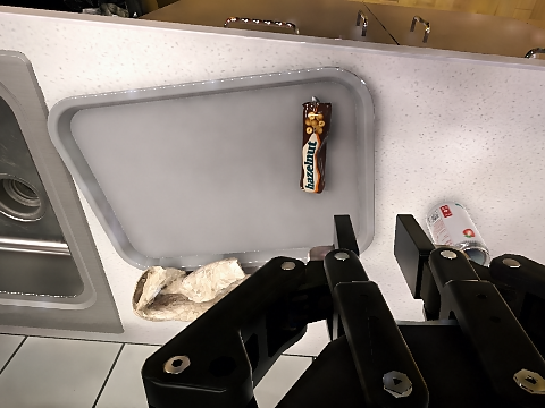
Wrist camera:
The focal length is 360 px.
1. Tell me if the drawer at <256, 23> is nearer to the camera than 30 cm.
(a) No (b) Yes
(a)
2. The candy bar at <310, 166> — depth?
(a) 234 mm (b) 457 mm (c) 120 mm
(b)
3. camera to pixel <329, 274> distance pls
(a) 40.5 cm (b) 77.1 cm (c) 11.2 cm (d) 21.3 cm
(c)
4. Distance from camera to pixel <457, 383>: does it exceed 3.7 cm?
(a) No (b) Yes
(b)
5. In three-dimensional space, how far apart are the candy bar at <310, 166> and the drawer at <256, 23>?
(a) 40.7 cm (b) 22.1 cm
(b)
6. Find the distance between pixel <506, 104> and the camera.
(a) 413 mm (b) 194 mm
(a)
